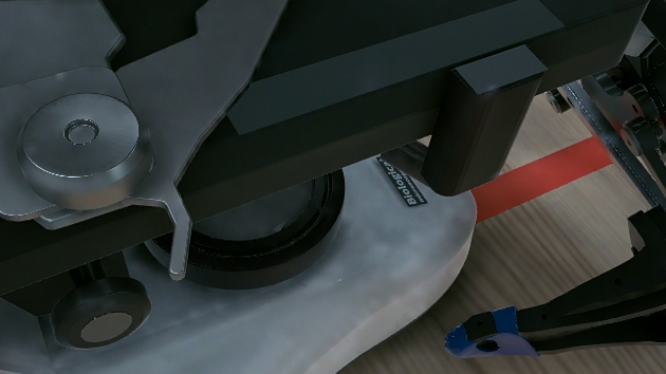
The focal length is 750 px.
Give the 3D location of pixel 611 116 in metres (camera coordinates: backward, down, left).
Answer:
(-0.281, -0.026, -0.105)

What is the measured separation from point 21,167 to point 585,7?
10.1 cm

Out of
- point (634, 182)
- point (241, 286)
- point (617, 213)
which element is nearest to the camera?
point (241, 286)

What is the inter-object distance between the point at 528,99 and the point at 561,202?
23.6cm

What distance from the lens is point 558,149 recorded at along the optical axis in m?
0.376

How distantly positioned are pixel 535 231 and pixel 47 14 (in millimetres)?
263

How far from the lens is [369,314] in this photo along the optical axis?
9.83 inches

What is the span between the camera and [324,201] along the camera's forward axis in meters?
0.234

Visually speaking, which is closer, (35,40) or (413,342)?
(35,40)

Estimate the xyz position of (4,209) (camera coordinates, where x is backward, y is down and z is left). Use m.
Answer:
(-0.099, 0.003, 0.043)

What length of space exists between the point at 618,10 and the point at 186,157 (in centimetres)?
8.7

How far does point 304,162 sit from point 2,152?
4.6 centimetres

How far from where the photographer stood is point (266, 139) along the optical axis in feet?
0.387

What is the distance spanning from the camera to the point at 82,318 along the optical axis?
0.176 metres

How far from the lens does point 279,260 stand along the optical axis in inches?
8.64

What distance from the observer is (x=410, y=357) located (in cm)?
29.9

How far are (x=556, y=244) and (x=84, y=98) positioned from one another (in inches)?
10.74

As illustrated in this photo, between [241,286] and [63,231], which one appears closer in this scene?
[63,231]

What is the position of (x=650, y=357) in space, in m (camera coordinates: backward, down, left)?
(-0.306, 0.071, -0.131)

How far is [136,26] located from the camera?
0.128 meters

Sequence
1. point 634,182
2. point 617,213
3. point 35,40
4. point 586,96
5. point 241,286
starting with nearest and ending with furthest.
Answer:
point 35,40, point 241,286, point 634,182, point 586,96, point 617,213

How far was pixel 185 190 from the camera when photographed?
4.62 inches

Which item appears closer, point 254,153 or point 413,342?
point 254,153
